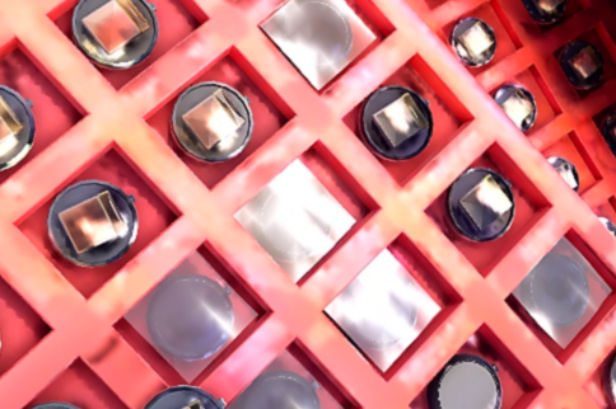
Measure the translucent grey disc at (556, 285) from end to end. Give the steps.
Actual size ≈ 4.7 cm
Opposite edges: (535, 264), (590, 319)
Size in the image = √((590 - 535)² + (319 - 264)²) = 78 px
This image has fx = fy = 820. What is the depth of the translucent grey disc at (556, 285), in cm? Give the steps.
Depth = focal length × actual size / size in the image = 820 × 4.7 / 78 = 49.4 cm
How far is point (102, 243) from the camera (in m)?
0.413
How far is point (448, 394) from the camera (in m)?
0.455
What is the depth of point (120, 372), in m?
0.399
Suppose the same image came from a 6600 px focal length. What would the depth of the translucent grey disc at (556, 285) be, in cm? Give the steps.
Depth = focal length × actual size / size in the image = 6600 × 4.7 / 78 = 397.7 cm
